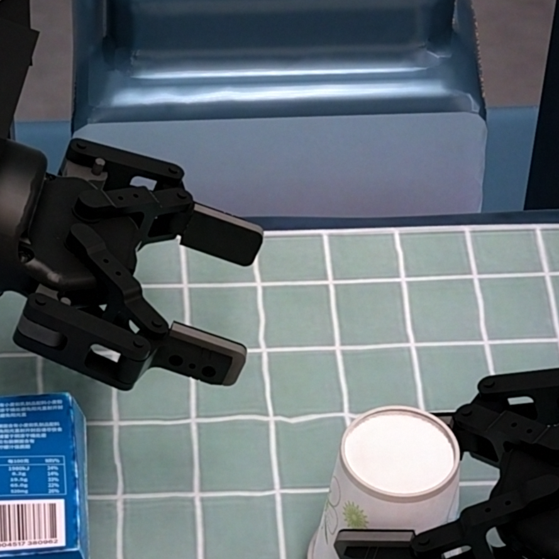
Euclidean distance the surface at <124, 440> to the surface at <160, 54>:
34.0 centimetres
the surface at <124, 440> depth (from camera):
110.9 centimetres
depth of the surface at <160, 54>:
137.0 centimetres
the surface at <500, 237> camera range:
122.0 centimetres
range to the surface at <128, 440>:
110.9 centimetres
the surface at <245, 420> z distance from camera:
112.2 centimetres
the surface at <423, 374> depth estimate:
114.8 centimetres
